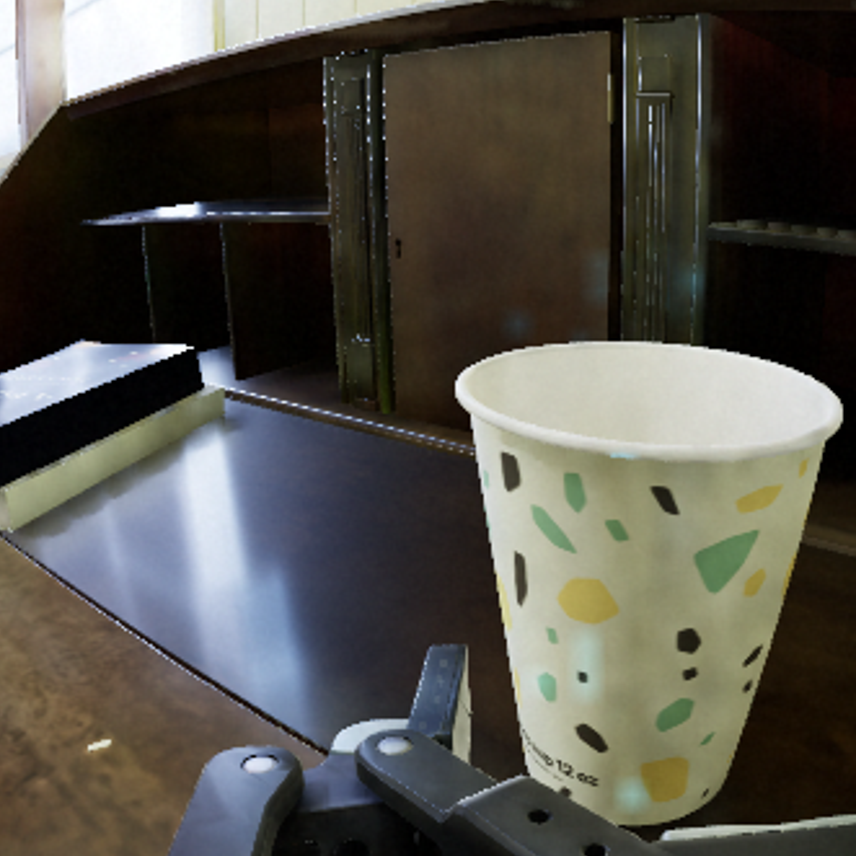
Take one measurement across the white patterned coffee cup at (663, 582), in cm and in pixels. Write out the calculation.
Physical span ≈ 7.0 cm
Edge pixels: (489, 527), (778, 619)
Span in pixels = sqrt((778 - 489)^2 + (619 - 527)^2) = 303 px
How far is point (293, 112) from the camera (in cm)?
82.2
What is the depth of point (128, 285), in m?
0.763
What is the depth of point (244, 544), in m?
0.365
